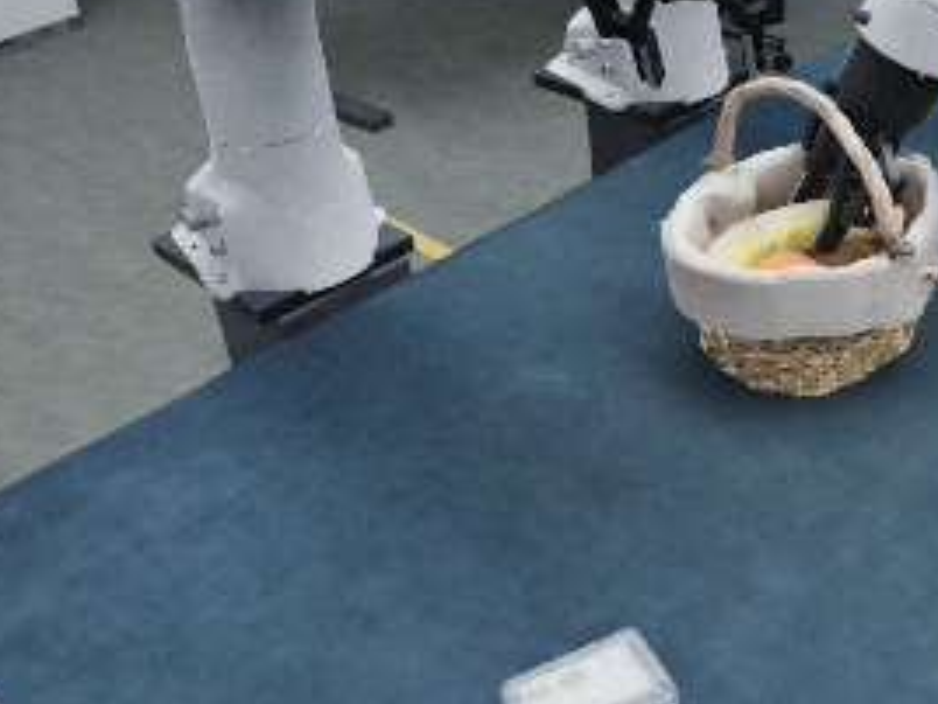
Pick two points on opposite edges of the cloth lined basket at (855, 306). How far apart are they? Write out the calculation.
Physical size ≈ 21.3 cm
Opposite edges: (693, 183), (916, 320)
Size in pixels = sqrt((916 - 693)^2 + (320 - 183)^2) = 262 px
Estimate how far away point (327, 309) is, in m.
1.186
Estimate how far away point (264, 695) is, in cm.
79.5
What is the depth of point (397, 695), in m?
0.786
